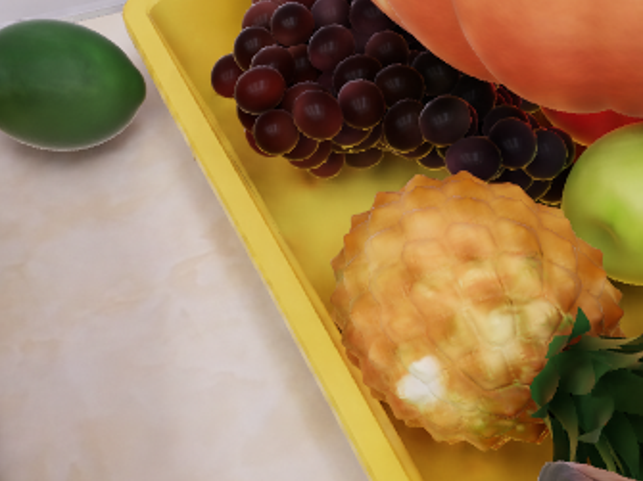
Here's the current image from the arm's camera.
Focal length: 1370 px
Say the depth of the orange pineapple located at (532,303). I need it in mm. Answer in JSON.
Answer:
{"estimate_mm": 465}
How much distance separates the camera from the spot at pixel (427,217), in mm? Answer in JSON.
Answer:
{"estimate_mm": 485}
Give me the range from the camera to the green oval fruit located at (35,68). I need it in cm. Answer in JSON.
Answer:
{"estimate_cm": 61.1}
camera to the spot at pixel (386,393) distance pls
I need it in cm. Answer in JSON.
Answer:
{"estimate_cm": 50.3}
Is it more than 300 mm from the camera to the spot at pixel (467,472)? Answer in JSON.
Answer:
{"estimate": true}
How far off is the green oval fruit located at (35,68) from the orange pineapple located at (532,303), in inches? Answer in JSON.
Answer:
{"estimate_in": 10.5}
